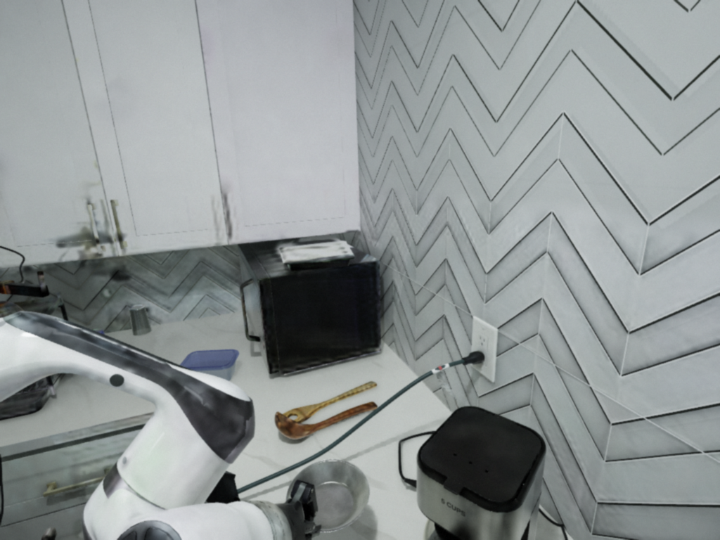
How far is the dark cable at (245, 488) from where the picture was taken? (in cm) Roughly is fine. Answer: 73
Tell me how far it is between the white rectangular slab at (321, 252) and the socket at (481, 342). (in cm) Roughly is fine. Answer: 58
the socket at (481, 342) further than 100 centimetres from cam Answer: no
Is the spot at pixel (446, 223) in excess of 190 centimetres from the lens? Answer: no
